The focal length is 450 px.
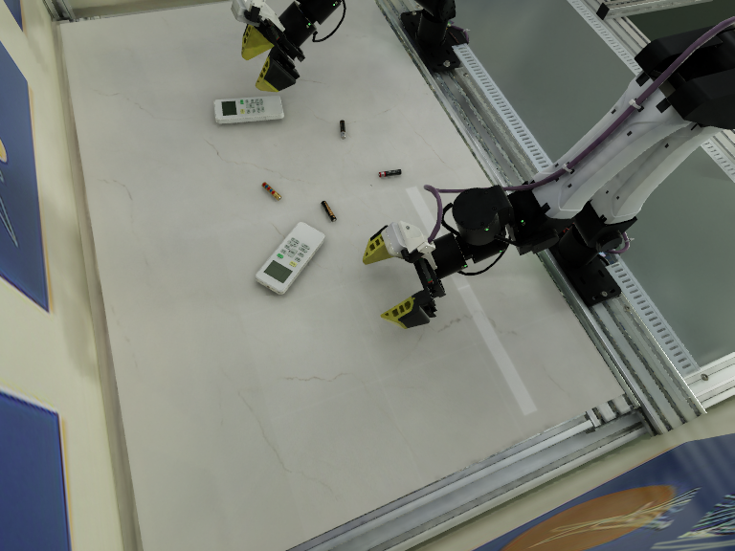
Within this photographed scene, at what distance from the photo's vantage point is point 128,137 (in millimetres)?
842

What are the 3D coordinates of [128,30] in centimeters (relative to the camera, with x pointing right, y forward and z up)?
(-52.0, 97.9, 53.4)

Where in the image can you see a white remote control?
(248,112)

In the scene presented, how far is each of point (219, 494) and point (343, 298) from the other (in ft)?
1.066

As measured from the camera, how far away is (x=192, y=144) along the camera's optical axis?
0.849 metres

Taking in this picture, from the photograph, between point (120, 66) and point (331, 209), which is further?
point (120, 66)

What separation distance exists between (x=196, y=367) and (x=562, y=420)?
54.8 cm

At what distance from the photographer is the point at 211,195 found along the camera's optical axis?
800 millimetres

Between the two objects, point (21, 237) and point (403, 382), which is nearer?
point (21, 237)

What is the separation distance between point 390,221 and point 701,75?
1.551ft

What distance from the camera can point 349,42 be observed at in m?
1.035

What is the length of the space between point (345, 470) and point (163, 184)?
0.574 meters

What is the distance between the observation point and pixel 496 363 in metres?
0.707

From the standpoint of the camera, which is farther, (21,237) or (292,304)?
(292,304)

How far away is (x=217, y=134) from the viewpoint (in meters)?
0.867

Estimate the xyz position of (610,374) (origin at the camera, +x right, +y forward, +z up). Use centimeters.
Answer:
(38.7, 71.8, -15.8)

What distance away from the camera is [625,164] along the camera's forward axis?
530 mm

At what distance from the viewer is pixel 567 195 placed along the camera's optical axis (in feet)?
1.830
